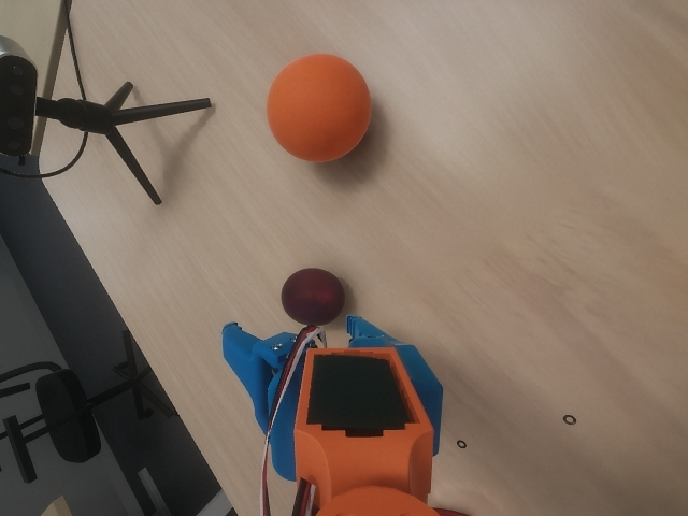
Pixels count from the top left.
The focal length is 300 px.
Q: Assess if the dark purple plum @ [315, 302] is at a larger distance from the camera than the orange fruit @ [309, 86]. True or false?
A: true
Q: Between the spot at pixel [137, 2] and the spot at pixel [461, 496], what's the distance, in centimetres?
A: Measured in 3D, the distance from the spot at pixel [137, 2] to the spot at pixel [461, 496] is 60.0 cm.
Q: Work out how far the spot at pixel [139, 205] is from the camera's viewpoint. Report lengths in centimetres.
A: The spot at pixel [139, 205] has a depth from the camera of 38.9 cm.
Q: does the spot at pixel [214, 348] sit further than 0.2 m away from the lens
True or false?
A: true
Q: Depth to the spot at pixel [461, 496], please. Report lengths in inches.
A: The camera is separated from the spot at pixel [461, 496] by 10.0 in.
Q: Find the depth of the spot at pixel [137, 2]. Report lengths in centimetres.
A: From where the picture was taken, the spot at pixel [137, 2] is about 32.9 cm away.
